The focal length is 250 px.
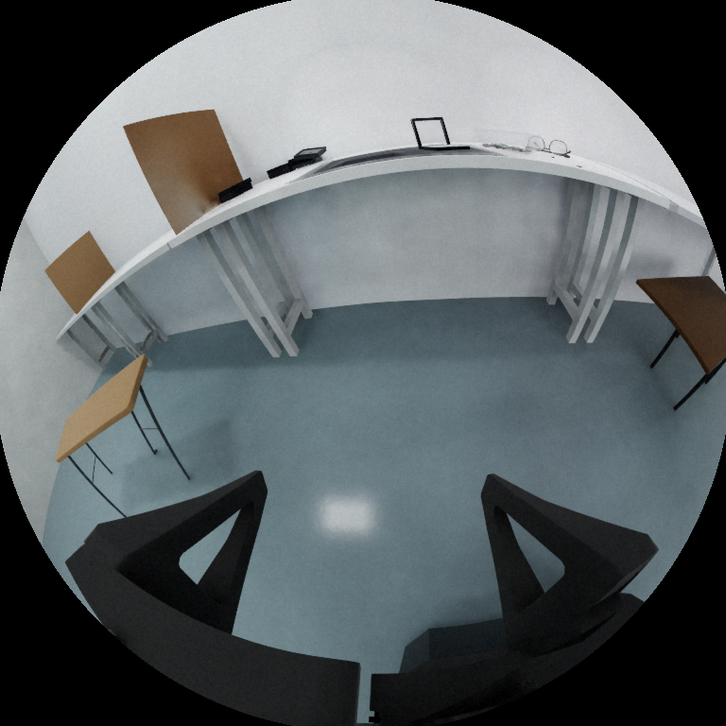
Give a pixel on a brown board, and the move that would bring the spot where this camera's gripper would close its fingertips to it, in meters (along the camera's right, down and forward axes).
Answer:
(169, 162), offset (-0.594, -0.667, 0.339)

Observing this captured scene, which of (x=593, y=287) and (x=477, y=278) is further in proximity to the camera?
(x=477, y=278)

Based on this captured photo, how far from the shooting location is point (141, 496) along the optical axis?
2.722 feet

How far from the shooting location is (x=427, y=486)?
0.697 metres

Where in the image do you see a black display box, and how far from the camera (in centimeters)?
(426, 129), 44.3 centimeters

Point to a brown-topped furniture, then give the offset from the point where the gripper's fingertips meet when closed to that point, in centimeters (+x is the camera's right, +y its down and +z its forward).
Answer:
(641, 285), offset (86.9, -29.6, 32.4)

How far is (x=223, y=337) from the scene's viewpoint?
1.452m

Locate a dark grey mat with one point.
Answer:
(357, 161)

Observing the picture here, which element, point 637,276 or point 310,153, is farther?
point 637,276

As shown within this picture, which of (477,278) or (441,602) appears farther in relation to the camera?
(477,278)

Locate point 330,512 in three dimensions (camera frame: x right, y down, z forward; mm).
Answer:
(-103, 473, 705)

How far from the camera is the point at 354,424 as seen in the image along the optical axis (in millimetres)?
890

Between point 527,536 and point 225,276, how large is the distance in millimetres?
1344

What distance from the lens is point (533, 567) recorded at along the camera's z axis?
441 mm

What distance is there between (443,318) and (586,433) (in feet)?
2.592

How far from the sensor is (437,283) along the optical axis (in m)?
1.141

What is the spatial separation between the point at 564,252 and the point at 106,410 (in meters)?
1.858

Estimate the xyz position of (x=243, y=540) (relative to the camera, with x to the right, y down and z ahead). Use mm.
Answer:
(-48, 70, 76)

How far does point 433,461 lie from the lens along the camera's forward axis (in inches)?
29.22

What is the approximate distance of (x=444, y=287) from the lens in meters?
1.155

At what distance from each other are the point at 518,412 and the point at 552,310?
2.082 feet
